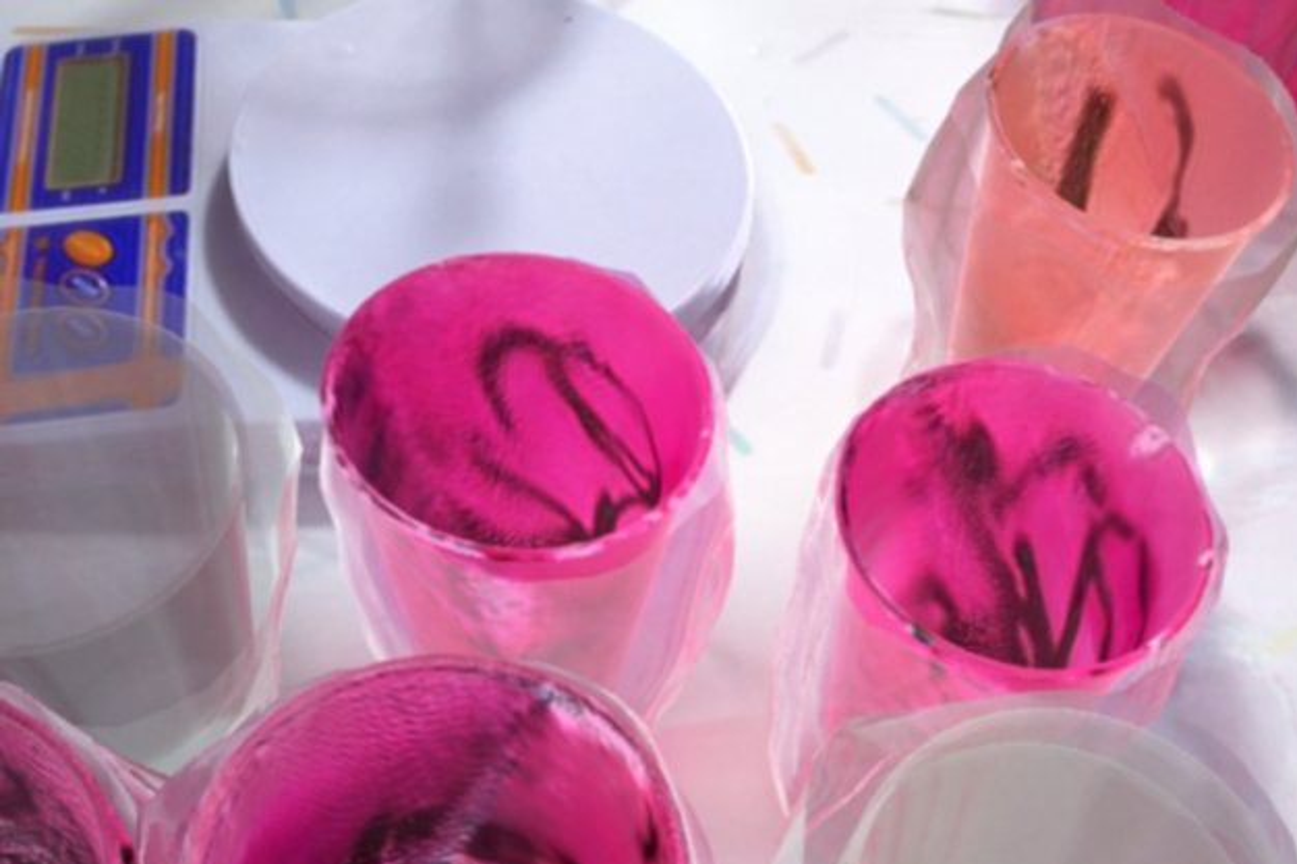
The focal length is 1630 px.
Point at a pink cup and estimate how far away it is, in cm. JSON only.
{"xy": [558, 452], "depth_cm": 37.0}
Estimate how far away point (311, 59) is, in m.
0.46
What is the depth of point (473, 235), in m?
0.43
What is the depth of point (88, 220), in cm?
44.2
